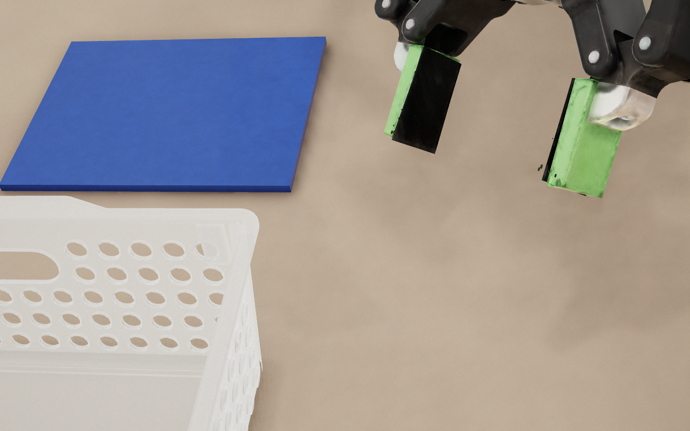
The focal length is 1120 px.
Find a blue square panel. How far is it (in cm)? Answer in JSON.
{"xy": [238, 116], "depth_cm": 53.6}
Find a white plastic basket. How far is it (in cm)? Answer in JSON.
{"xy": [27, 394], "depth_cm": 43.1}
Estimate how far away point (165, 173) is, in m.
0.512
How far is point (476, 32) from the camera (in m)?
0.438
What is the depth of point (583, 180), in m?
0.373
